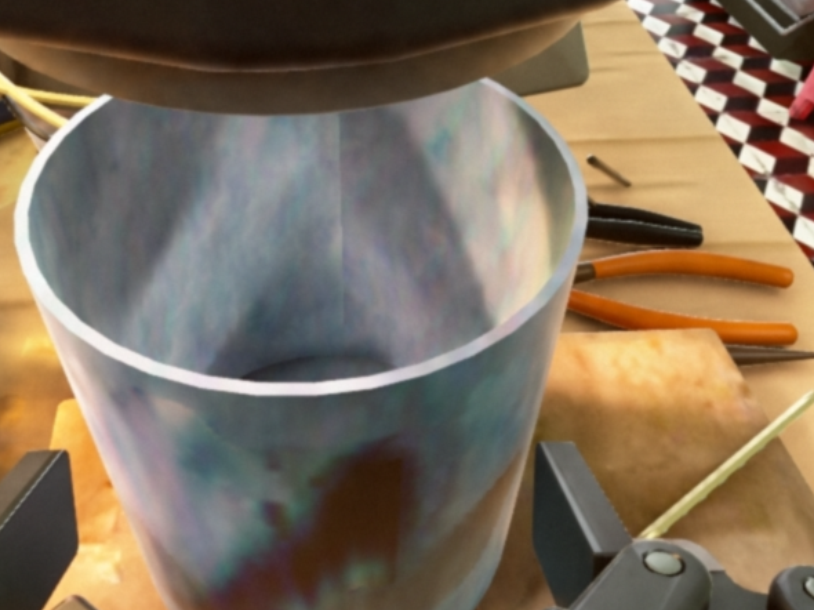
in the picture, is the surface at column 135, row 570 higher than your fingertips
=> no
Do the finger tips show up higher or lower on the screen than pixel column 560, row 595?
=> higher
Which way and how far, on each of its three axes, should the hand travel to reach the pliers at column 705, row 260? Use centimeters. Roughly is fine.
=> 14 to the right, 1 up and 15 forward
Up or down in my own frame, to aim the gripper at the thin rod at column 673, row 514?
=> down
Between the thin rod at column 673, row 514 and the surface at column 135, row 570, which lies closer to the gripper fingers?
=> surface at column 135, row 570
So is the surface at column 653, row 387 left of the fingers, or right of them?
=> right
